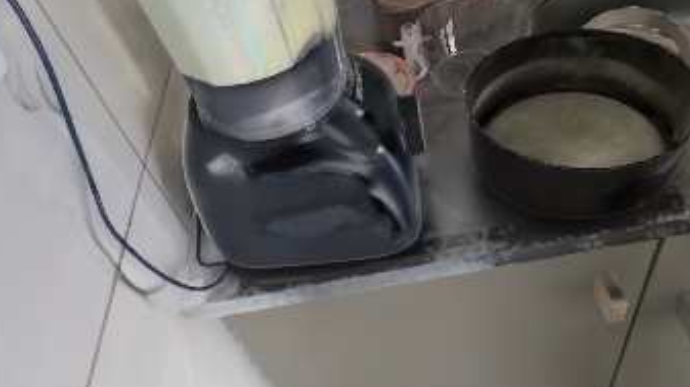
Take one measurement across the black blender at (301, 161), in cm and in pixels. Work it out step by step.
Actual size ≈ 20.5 cm
Opposite edges: (186, 178), (425, 144)
Apparent size = √((425 − 186)² + (178 − 144)²) = 241 px
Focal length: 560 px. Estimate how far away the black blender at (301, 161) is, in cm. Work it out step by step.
Distance = focal length × actual size ÷ apparent size = 560 × 20.5 ÷ 241 = 47.6 cm
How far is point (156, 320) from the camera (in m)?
0.491
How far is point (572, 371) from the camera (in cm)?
72.5
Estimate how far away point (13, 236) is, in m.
0.336
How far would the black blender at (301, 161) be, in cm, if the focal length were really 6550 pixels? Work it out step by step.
Distance = focal length × actual size ÷ apparent size = 6550 × 20.5 ÷ 241 = 557.2 cm
